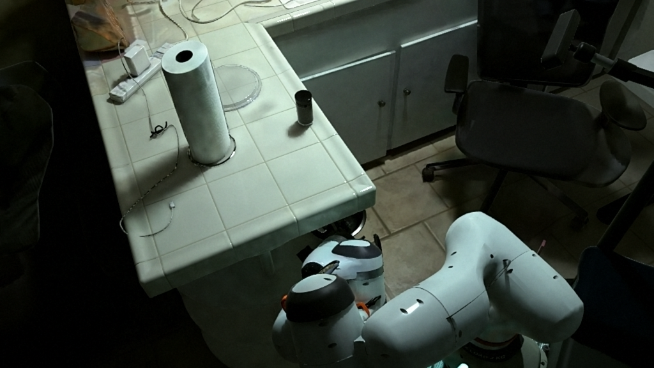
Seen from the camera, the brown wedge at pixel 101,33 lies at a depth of one hundred fifty-two centimetres.
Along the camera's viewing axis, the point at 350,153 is one hundred twenty-eight centimetres out.
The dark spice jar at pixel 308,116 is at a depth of one hundred thirty-three centimetres.
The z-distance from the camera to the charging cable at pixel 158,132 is one hundred thirty-six centimetres.
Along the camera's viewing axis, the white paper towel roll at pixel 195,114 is one hundred sixteen centimetres out.
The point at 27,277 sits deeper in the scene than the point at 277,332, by eighty-six centimetres.
